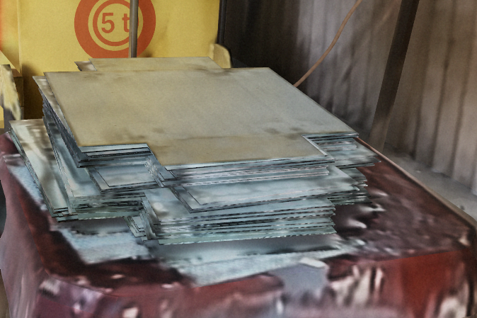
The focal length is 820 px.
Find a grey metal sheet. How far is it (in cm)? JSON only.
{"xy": [186, 123], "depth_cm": 61.8}
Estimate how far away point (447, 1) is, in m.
1.98
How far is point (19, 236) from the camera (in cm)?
55.0
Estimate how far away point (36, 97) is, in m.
1.76
